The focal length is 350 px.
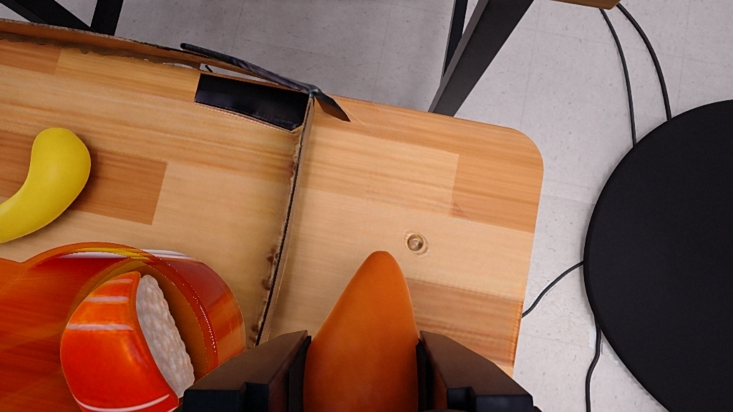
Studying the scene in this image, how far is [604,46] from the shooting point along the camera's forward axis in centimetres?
72.1

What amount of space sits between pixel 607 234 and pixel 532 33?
0.43 m

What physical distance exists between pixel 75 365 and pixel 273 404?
107mm

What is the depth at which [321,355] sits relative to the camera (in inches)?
3.38

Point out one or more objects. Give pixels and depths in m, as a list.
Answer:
- yellow banana (46,184): 0.141 m
- orange carrot (374,365): 0.081 m

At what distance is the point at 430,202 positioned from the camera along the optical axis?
0.16 metres

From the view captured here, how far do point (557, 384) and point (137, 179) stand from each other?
2.518 ft

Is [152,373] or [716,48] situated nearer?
[152,373]

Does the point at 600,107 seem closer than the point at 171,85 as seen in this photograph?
No

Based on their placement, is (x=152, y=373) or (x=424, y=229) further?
(x=424, y=229)

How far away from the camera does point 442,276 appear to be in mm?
156

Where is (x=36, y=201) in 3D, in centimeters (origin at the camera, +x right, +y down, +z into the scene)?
(-13.4, -0.2, 14.1)

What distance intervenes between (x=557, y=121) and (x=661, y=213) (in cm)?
25.3

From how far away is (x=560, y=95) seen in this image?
71.1cm

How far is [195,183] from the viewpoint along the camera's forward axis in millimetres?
160

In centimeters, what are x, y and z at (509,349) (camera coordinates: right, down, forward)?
(6.3, 6.3, 15.3)

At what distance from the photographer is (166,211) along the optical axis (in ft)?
0.52

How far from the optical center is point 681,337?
2.068 feet
